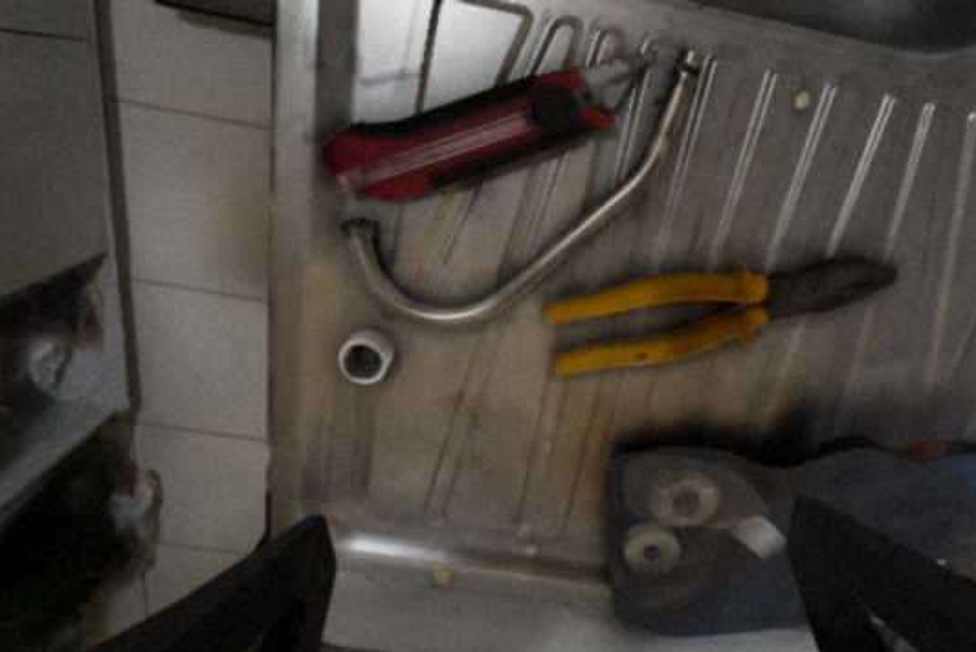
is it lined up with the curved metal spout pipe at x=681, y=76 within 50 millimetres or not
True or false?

False

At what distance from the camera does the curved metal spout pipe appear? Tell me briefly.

Depth: 303 millimetres.

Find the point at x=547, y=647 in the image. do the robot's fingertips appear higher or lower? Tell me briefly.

The robot's fingertips are higher in the image.

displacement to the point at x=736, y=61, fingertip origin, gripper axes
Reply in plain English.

105 millimetres to the right, 87 millimetres up and 259 millimetres forward from the fingertips.

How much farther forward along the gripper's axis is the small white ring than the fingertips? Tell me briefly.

242 millimetres.

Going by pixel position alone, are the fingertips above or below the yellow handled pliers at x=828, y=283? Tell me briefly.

In the image, the fingertips are below the yellow handled pliers at x=828, y=283.

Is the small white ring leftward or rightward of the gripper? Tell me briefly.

Left, I think.

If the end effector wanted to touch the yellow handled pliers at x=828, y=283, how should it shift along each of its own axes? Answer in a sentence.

It's 173 millimetres to the right, 35 millimetres down and 243 millimetres forward in the gripper's frame.

